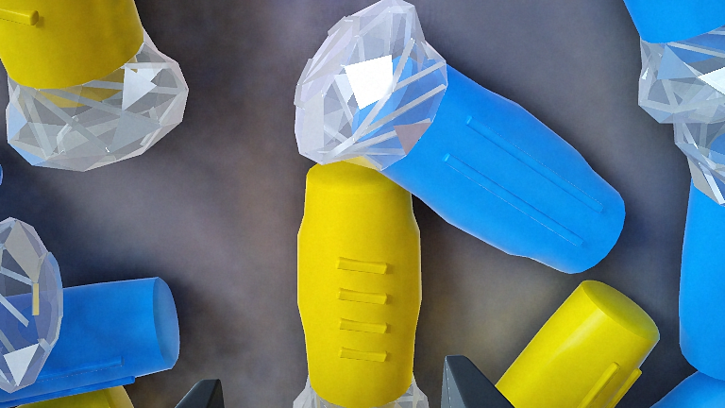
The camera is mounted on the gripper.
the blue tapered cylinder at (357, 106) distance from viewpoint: 100 mm
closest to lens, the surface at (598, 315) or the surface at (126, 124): The surface at (126, 124)
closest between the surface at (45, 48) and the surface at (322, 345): The surface at (45, 48)
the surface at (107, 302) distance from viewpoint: 133 mm
